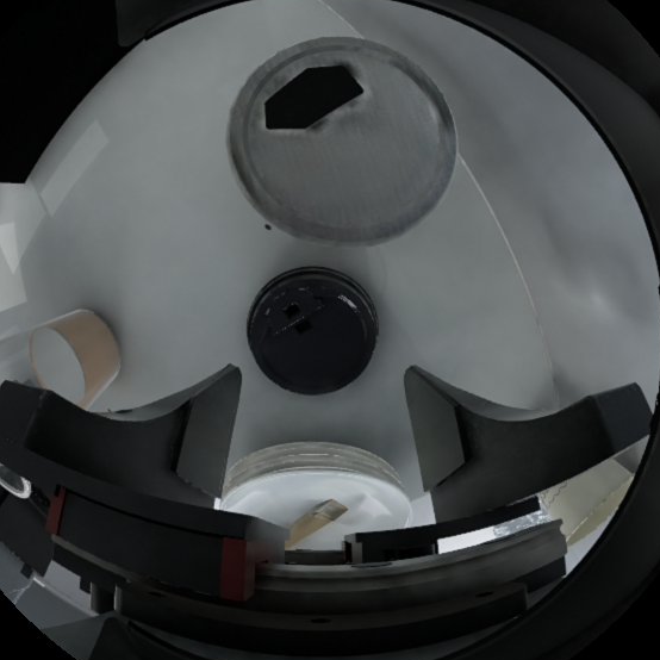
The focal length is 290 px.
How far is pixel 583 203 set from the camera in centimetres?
9.2

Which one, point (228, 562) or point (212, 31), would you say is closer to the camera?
point (228, 562)

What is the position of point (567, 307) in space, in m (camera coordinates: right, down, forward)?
(0.166, -0.013, 0.157)

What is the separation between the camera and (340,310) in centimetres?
18.0

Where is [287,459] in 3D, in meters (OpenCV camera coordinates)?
(-0.028, 0.086, 0.180)

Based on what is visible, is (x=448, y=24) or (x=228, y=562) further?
(x=448, y=24)

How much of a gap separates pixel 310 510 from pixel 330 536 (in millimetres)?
51

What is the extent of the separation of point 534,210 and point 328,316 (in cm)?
14.5

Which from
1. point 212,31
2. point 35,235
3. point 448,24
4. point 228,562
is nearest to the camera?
point 228,562

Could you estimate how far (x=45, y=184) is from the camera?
13.9cm

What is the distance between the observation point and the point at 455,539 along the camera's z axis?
32.9cm

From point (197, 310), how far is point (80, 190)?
143 millimetres

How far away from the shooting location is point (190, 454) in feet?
0.28

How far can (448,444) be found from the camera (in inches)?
3.64

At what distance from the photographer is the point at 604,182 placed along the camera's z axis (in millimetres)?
72

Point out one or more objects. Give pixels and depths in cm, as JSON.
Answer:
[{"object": "black lid", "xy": [303, 343], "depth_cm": 18.7}, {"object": "wooden brush", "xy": [300, 529], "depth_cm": 21.2}]

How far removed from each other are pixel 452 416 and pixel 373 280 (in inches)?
4.67

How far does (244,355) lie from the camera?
8.00 inches
